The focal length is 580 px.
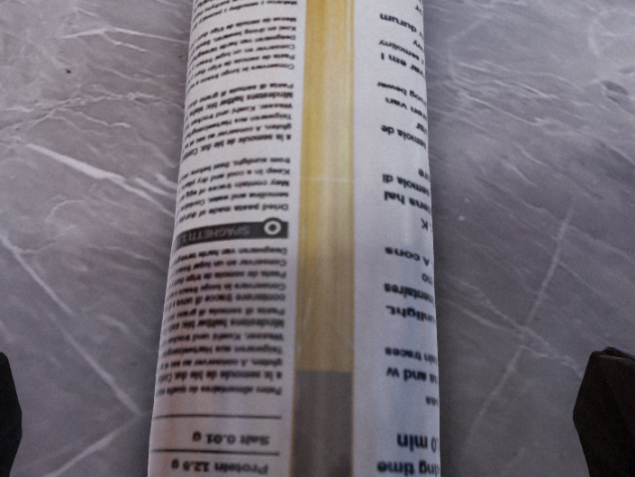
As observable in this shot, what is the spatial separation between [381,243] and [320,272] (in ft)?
0.052

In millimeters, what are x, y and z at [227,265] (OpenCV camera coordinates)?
(-19, 6, 123)

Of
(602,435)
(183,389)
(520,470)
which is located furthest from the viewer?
(520,470)

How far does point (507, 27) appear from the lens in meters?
0.190

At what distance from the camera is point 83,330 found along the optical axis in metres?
0.152

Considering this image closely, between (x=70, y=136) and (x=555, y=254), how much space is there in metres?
0.144

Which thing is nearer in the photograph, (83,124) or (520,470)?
(520,470)

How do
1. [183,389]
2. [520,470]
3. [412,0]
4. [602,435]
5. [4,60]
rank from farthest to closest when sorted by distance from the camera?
[4,60], [412,0], [520,470], [183,389], [602,435]

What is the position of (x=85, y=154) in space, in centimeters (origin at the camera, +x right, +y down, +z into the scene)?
(-6.9, -2.5, 17.2)

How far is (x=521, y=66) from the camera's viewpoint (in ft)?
0.605

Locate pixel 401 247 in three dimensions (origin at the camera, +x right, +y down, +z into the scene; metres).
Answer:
(0.018, 0.002, 0.129)

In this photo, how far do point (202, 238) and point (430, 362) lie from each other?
5.6 centimetres

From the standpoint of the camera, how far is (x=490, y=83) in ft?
0.597

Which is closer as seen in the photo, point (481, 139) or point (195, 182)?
point (195, 182)

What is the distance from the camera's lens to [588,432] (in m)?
0.085

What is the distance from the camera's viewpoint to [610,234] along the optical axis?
162 mm

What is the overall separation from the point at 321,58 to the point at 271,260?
53 mm

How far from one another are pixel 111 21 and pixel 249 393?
0.461 ft

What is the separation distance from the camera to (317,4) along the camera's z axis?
148 mm

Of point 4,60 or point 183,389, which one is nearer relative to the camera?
point 183,389

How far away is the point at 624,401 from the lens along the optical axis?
7.5cm

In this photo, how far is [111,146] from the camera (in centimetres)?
17.3

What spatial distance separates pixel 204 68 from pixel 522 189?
0.094m
